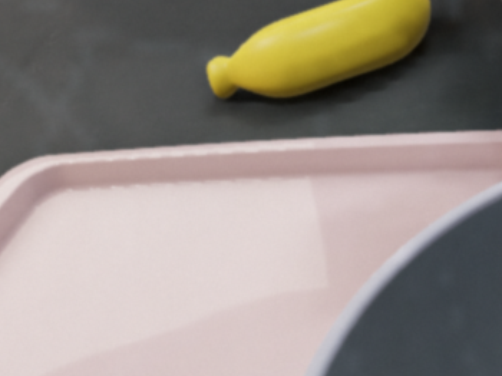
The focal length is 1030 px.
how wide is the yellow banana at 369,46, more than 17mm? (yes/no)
yes
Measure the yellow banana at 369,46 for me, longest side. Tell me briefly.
At full length, the yellow banana at 369,46 measures close to 93mm.
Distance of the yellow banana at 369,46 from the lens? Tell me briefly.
The yellow banana at 369,46 appears at a camera distance of 401mm.
